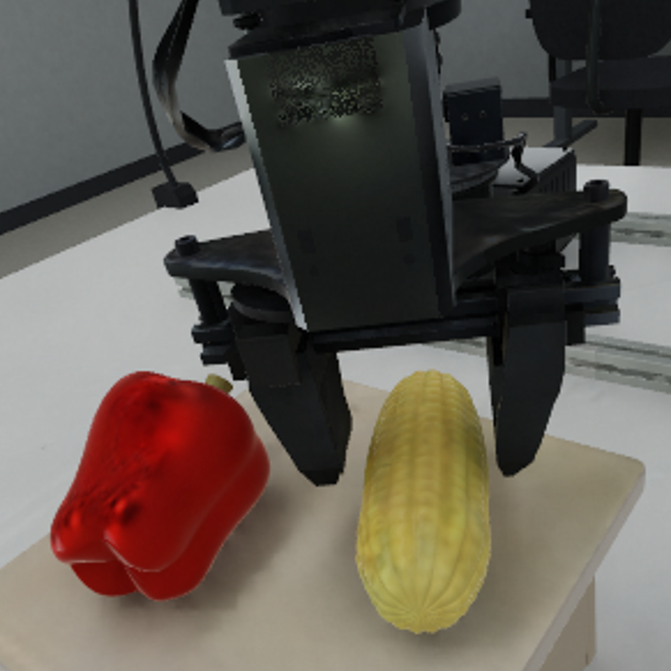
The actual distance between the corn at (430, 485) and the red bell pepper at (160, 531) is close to 0.07 meters.
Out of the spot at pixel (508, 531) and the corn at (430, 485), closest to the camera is the corn at (430, 485).
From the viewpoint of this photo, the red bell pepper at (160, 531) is 0.17 meters away.
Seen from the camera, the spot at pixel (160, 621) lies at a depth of 0.18 meters.
